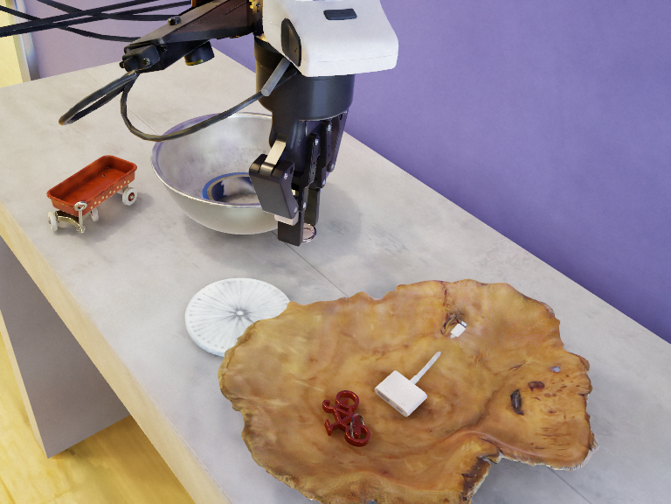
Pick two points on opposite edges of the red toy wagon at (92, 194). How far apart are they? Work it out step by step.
Physical size ≈ 11.2 cm
Edges: (48, 221), (137, 168)
Size in the image = √((137 − 48)² + (221 − 168)²) = 104 px
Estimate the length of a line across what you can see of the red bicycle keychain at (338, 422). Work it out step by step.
Physical size ≈ 3.2 cm
Edges: (325, 427), (361, 415)
Size in the image = √((361 − 325)² + (427 − 415)²) = 38 px
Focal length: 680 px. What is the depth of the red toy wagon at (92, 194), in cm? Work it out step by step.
Distance from the camera = focal length × physical size ÷ size in the image = 680 × 11.2 ÷ 104 = 73.2 cm
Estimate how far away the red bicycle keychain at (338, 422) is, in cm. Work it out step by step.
Distance from the camera = focal length × physical size ÷ size in the image = 680 × 3.2 ÷ 38 = 57.3 cm
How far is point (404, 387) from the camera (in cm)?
58.7
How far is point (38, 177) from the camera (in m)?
0.816
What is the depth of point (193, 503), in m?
1.318
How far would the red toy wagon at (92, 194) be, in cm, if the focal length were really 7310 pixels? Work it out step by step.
Distance from the camera = focal length × physical size ÷ size in the image = 7310 × 11.2 ÷ 104 = 787.2 cm
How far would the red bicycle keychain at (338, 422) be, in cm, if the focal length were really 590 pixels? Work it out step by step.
Distance from the camera = focal length × physical size ÷ size in the image = 590 × 3.2 ÷ 38 = 49.7 cm
